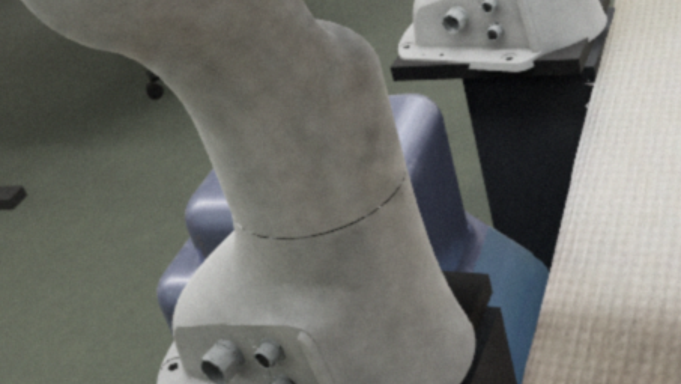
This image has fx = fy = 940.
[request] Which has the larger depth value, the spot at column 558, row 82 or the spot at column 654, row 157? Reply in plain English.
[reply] In terms of distance to the camera, between the spot at column 558, row 82 and the spot at column 654, row 157 the larger belongs to the spot at column 558, row 82.
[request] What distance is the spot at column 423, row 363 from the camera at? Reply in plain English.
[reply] From the viewpoint of this photo, the spot at column 423, row 363 is 0.580 metres away.
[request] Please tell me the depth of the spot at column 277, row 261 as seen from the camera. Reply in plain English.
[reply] In camera coordinates, the spot at column 277, row 261 has a depth of 0.543 metres.
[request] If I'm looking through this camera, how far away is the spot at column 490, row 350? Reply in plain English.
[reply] The camera sees the spot at column 490, row 350 at a depth of 0.650 metres.
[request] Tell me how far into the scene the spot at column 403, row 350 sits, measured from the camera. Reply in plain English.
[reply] The estimated depth of the spot at column 403, row 350 from the camera is 0.571 metres.
